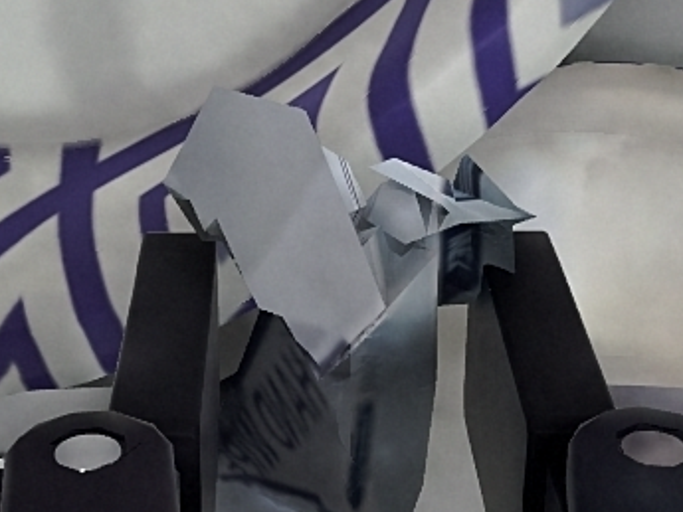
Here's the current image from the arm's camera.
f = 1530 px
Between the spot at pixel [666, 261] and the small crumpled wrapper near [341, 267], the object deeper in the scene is the spot at pixel [666, 261].
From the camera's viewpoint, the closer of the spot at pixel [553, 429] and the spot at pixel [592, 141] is the spot at pixel [553, 429].
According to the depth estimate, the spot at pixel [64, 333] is 19.3 cm from the camera.
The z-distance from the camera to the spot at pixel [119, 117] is 21.6 cm.
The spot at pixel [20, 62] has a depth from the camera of 21.5 cm.
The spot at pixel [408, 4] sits 18.7 cm from the camera.
